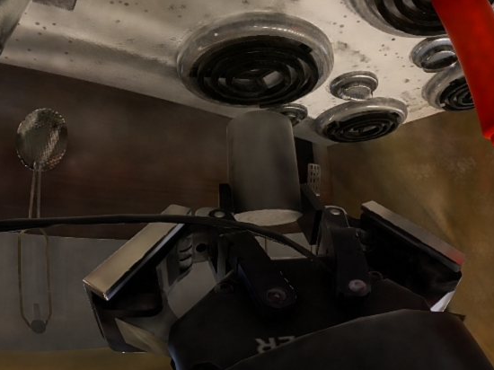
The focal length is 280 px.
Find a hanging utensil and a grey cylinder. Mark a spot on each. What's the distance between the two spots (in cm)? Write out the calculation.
Hanging utensil: pixel (48, 125), depth ≈ 16.2 cm
Grey cylinder: pixel (275, 193), depth ≈ 14.1 cm
Gap across the image ≈ 14.6 cm
Depth gap = 16.2 - 14.1 = 2.1 cm
Total distance = √(gap across the image² + depth gap²) = √(14.6² + 2.1²) = 14.8 cm
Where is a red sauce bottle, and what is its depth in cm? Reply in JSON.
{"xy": [480, 45], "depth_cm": 8.1}
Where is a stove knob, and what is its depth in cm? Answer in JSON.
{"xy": [357, 90], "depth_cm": 24.4}
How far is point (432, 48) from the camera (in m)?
0.171
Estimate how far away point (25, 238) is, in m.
0.166
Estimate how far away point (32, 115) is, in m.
0.148
